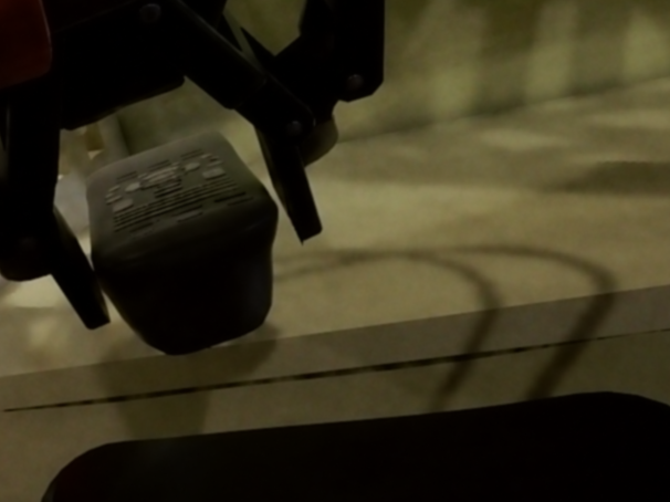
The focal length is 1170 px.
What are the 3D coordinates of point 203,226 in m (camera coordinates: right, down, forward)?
(-0.033, -0.006, 0.290)

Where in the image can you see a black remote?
[165, 246]

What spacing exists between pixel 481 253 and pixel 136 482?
0.202 metres

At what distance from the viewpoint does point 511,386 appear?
355mm

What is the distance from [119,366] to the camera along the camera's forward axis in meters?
0.397

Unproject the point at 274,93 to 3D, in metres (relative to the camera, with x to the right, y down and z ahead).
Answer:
(-0.015, -0.038, 0.284)

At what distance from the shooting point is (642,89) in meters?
0.550

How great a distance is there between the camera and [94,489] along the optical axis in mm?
513

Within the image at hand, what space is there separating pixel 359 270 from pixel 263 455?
0.123m

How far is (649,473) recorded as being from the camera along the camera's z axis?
405mm

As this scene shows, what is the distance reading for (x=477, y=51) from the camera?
1.905ft

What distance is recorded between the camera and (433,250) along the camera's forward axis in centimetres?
41.4

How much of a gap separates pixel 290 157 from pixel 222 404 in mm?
115

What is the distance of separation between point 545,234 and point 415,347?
0.224 ft

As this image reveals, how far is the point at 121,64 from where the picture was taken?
0.874 feet
